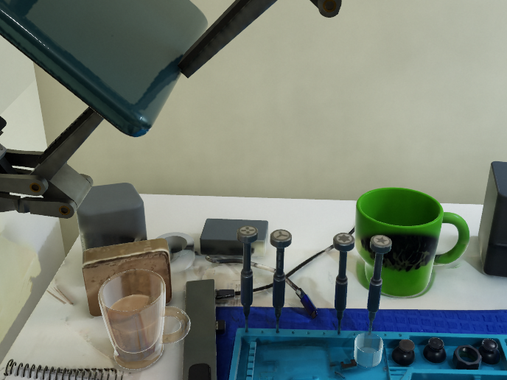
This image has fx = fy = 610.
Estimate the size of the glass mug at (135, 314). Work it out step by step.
Actual size ≈ 9.0 cm
Opposite edges: (110, 277), (162, 353)
Size in pixels = √((162 − 110)² + (353 − 277)²) = 92 px
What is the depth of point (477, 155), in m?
0.86
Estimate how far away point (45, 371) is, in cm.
54.9
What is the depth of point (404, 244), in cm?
64.0
